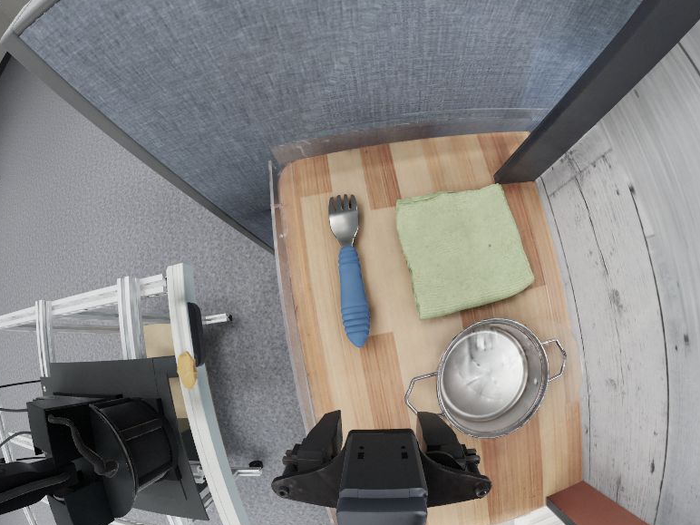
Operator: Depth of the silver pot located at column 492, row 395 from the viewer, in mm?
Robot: I'd say 242 millimeters.
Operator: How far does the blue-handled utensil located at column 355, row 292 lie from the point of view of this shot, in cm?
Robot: 25.8 centimeters from the camera.
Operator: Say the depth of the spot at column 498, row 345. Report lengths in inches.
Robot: 9.8 inches from the camera.
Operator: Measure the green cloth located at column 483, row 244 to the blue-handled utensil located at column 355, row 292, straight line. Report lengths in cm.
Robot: ~11.7 centimeters
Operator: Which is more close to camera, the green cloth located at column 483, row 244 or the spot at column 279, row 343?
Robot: Pretty sure it's the green cloth located at column 483, row 244.
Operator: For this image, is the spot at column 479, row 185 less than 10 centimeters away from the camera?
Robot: no
